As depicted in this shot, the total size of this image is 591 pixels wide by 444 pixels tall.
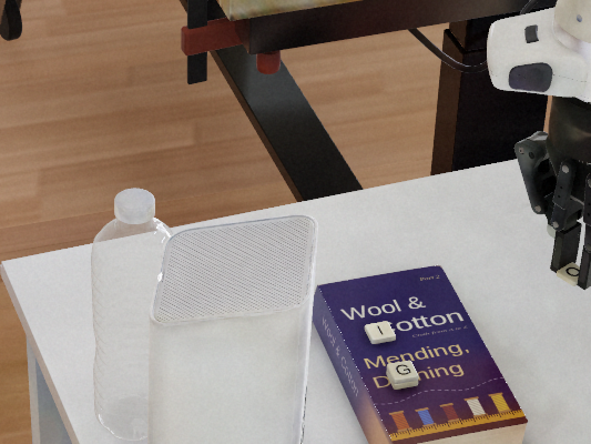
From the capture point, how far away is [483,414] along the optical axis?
4.722ft

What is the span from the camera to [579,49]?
4.524 ft

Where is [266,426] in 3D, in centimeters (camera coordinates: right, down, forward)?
(-1.9, 13.3, 129.5)

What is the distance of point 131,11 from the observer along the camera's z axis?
3128mm

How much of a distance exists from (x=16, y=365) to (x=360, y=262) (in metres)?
0.922

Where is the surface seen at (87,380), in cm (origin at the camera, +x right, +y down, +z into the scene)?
(-15.7, 11.9, 149.8)

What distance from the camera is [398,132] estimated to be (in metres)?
2.884

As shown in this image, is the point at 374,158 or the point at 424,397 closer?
the point at 424,397

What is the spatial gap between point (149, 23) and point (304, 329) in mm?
1898

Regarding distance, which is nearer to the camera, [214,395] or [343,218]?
[214,395]

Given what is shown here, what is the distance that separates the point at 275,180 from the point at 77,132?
304 mm

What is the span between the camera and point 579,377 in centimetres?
152.0

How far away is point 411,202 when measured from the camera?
1.695 metres

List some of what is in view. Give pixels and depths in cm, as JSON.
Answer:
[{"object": "white router", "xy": [226, 305], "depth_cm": 125.4}]

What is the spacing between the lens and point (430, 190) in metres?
1.710

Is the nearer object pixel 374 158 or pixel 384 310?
pixel 384 310

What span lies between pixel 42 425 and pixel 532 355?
16.59 inches

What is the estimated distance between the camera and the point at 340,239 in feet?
5.413
